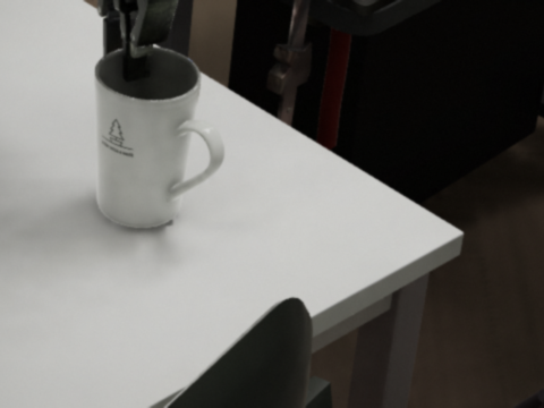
- true distance the white cup at x=142, y=130 to the point at x=516, y=257: 1.45 meters
- the white cup at x=142, y=130 z distance from camera: 1.68 meters
- depth at the point at x=240, y=323: 1.66 meters
- nearest pick (the point at x=155, y=381, the point at x=271, y=118): the point at x=155, y=381
- lens-to-point at x=200, y=379 distance: 0.92 meters
